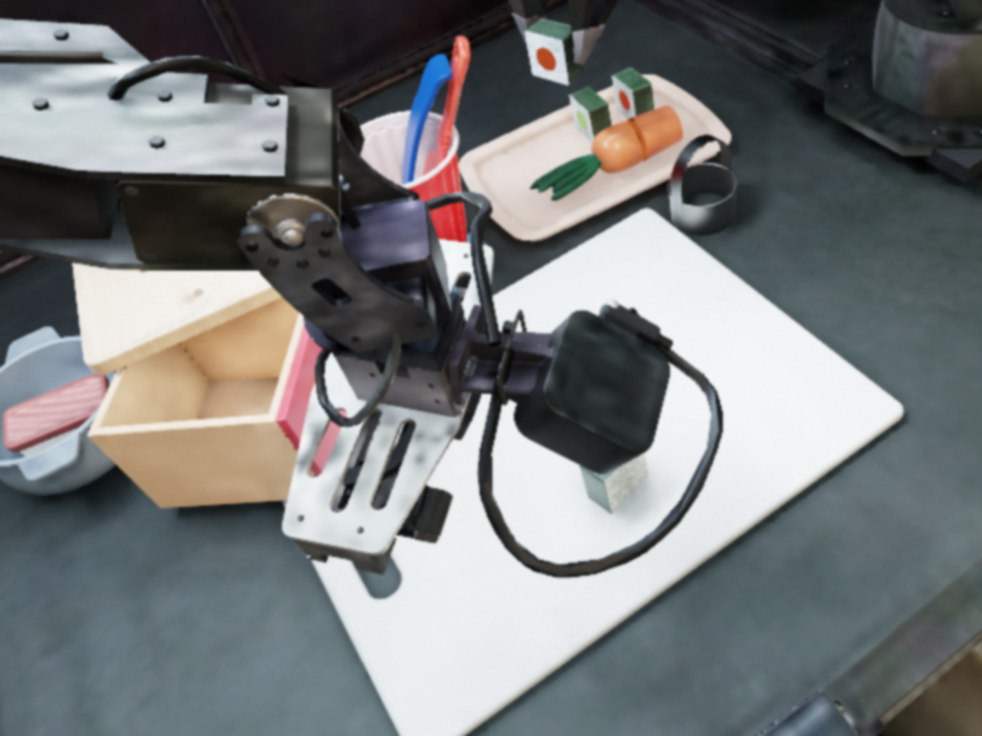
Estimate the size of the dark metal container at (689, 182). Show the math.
True size ≈ 8.0 cm
Edges: (702, 134), (702, 235)
Size in pixels = 235 − 134 = 101 px
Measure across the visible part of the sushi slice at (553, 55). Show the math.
True size ≈ 5.1 cm
Edges: (541, 18), (563, 84)
Size in pixels = √((563 − 541)² + (84 − 18)²) = 70 px
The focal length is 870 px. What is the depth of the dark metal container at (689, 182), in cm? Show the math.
Distance from the camera = focal length × true size / size in pixels = 870 × 8.0 / 101 = 68.9 cm
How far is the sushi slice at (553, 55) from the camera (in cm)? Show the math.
Distance from the camera = focal length × true size / size in pixels = 870 × 5.1 / 70 = 63.4 cm
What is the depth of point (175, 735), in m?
0.498
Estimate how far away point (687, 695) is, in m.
0.466
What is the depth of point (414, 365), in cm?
32.0
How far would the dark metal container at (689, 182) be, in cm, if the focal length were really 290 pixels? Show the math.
Distance from the camera = focal length × true size / size in pixels = 290 × 8.0 / 101 = 23.0 cm
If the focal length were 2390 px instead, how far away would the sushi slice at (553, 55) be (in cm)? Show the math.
Distance from the camera = focal length × true size / size in pixels = 2390 × 5.1 / 70 = 174.1 cm
